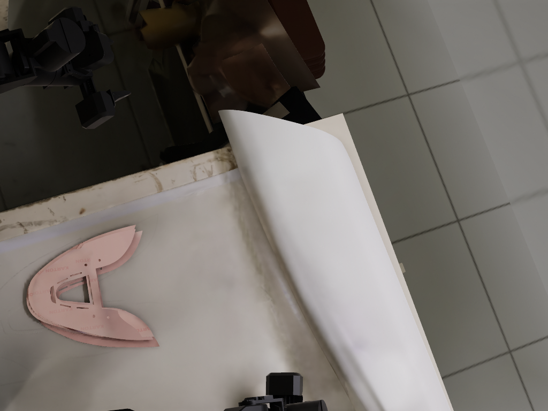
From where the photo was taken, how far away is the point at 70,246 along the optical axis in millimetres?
1911

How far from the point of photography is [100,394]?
1858 millimetres

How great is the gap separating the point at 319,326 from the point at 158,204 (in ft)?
1.232

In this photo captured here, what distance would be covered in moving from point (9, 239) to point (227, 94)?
2.403ft

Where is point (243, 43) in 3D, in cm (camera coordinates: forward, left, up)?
(243.2, 7.0, 37.4)

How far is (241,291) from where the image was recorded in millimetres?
1944

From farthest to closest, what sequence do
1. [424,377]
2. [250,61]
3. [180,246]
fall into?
[250,61], [180,246], [424,377]

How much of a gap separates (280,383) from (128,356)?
280 mm

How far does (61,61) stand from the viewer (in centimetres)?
151.7

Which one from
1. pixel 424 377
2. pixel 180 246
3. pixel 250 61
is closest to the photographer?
pixel 424 377

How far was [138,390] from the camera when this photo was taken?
73.66 inches

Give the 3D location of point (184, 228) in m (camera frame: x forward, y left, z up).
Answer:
(1.955, 0.165, -0.042)

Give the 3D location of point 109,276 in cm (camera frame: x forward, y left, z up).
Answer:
(191.0, 29.7, -12.9)

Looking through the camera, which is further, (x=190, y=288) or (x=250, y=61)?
(x=250, y=61)

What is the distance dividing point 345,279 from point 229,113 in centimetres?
38.6

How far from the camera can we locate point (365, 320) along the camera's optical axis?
1847mm

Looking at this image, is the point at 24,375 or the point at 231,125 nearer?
the point at 24,375

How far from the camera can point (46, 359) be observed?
185.7cm

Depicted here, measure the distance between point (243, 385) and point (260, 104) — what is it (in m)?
0.762

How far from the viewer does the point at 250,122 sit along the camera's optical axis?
1.965 m

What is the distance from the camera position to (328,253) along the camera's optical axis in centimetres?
188.8

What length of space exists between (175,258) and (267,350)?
0.237 meters
